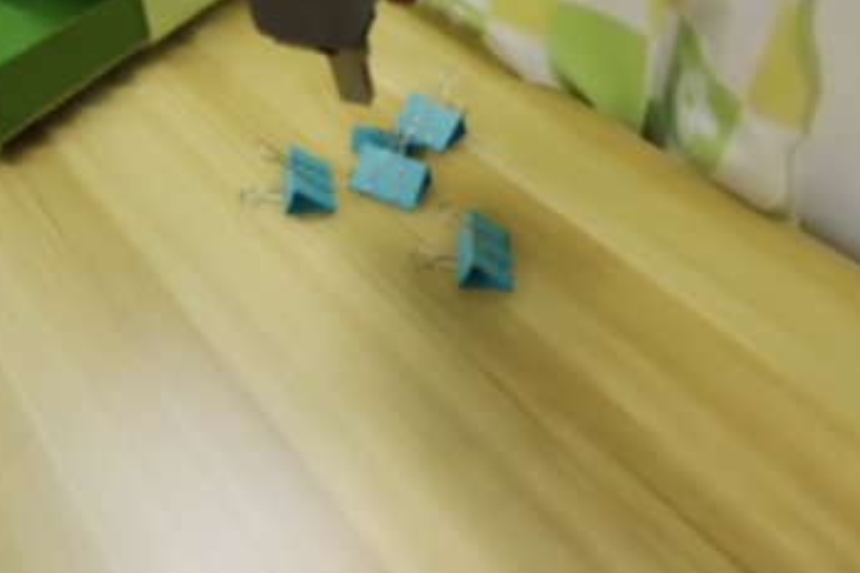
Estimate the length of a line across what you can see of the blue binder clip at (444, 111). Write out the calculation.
True size: about 4.2 cm
Edges: (411, 92), (463, 122)
Size in the image = sqrt((463 - 411)^2 + (122 - 92)^2) = 60 px
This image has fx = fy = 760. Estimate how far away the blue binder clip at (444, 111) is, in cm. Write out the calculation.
Distance = focal length * true size / size in the image = 760 * 4.2 / 60 = 53.2 cm
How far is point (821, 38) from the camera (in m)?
0.405
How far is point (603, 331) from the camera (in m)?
0.408
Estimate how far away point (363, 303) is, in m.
0.421
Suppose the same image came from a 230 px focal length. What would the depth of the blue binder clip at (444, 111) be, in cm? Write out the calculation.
Distance = focal length * true size / size in the image = 230 * 4.2 / 60 = 16.1 cm
